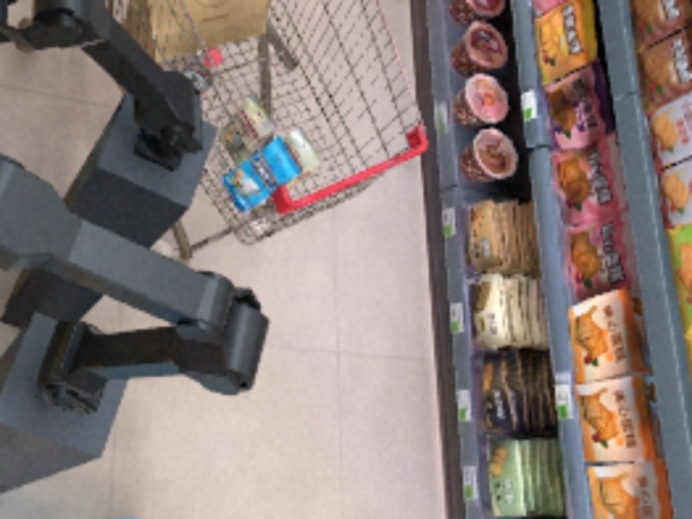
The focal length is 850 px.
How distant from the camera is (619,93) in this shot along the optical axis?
199.9 centimetres

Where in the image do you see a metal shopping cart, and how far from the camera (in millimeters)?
(277, 201), 1517 millimeters

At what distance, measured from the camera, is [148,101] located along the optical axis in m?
1.023

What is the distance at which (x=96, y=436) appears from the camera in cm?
103.6

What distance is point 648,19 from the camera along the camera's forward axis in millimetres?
1989

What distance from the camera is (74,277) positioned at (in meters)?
0.637

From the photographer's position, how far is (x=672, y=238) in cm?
185.9

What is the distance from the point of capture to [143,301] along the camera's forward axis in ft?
2.141

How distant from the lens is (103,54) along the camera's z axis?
90.9cm
